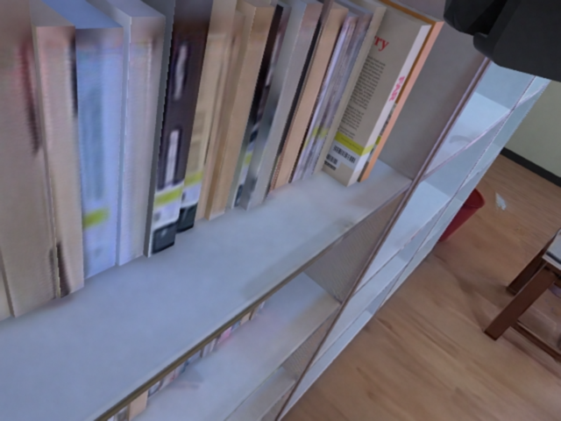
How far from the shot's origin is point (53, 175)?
24.1cm

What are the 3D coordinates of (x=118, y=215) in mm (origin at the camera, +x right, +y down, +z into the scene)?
(-123, 4, 313)

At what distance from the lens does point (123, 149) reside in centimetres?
27.6

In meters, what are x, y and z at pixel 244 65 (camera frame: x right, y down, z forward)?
(-0.028, -0.113, 0.320)

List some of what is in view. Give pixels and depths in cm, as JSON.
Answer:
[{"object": "shelf book", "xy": [57, 147], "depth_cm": 23.2}, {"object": "cream book", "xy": [359, 125], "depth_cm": 49.7}]

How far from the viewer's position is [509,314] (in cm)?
159.4

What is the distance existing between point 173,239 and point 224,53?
17.0cm

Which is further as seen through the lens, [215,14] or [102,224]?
[102,224]

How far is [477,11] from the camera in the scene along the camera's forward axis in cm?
13.7

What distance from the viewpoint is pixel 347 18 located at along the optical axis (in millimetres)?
391

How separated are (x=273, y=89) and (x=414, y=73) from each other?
195 mm

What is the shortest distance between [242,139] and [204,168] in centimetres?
4.8

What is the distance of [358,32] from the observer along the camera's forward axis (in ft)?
1.353

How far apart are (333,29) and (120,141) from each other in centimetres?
22.9

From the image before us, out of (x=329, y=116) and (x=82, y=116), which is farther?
(x=329, y=116)

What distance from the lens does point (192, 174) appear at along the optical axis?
35.3cm

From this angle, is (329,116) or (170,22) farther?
(329,116)

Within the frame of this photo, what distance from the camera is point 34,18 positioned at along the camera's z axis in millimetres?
193
